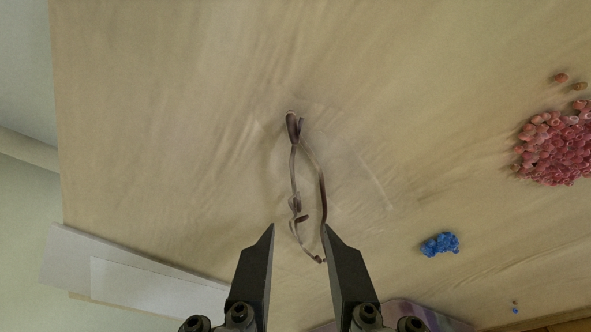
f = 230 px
The camera depth at the spot at pixel (375, 316) is 6.9 cm.
Given the spot at pixel (247, 261) and the spot at pixel (52, 154), the farther one from the lens is the spot at pixel (52, 154).
When the spot at pixel (125, 272) and the spot at pixel (12, 134) are compared by camera distance, the farther is the spot at pixel (12, 134).
The camera's distance to the spot at pixel (21, 144) comes out to 103.5 cm.
The distance separating the spot at pixel (12, 134) and the spot at pixel (125, 272) is roughly 138.2 cm.
The range from the camera to the spot at pixel (27, 248) is 84.4 cm.
